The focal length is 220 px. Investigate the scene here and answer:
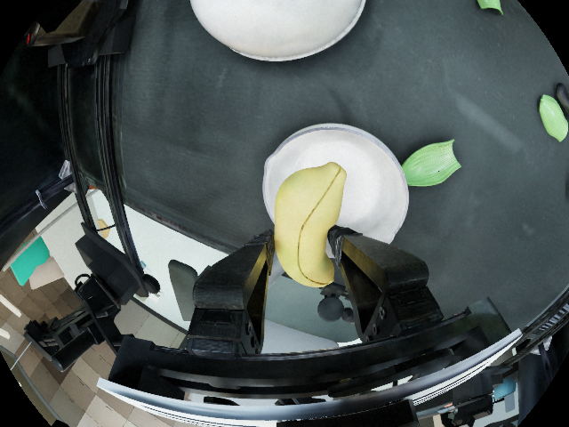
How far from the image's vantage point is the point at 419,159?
148 mm

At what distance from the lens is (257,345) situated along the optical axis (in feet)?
0.292

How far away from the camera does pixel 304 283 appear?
14.3 centimetres

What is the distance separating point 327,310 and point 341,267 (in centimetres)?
14.1

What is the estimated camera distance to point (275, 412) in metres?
0.030

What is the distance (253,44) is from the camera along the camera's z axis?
0.102 m

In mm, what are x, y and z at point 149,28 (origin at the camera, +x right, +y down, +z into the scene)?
(-143, -196, 139)

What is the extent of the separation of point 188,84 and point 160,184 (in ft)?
0.439

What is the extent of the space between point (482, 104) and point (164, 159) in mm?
323

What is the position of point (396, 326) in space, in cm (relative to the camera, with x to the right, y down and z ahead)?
(3.8, 3.9, 6.1)

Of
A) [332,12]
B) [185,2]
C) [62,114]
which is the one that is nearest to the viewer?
[332,12]

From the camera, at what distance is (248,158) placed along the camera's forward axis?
0.196 metres

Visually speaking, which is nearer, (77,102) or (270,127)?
(270,127)

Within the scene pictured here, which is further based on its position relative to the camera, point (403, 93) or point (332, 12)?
point (403, 93)

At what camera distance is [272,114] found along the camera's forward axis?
0.168m

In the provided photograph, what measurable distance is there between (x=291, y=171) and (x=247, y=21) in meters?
0.125

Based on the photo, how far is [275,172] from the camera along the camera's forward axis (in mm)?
179

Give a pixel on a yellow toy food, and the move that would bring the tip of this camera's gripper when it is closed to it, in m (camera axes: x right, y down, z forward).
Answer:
(301, 214), offset (-0.002, -0.012, -0.037)
